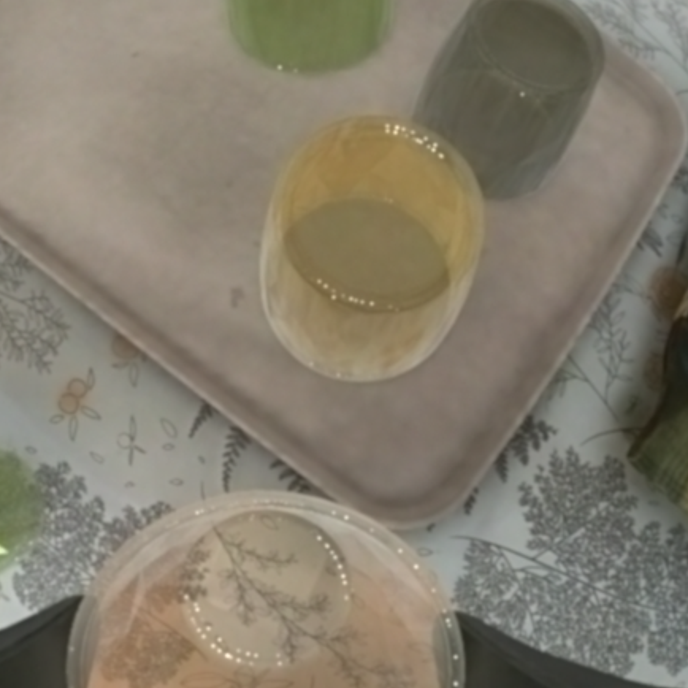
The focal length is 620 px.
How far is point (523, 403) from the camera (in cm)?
24.0
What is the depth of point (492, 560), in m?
0.251
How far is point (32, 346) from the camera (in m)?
0.272
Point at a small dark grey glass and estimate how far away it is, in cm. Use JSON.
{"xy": [533, 84], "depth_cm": 17.7}
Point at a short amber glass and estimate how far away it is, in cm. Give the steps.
Location: (374, 198)
Edges: (265, 222), (473, 275)
Size in the image = √((473 - 265)² + (275 - 222)²) = 215 px
Actual size ≈ 6.2 cm
Depth = focal length × actual size / size in the image = 620 × 6.2 / 215 = 17.9 cm
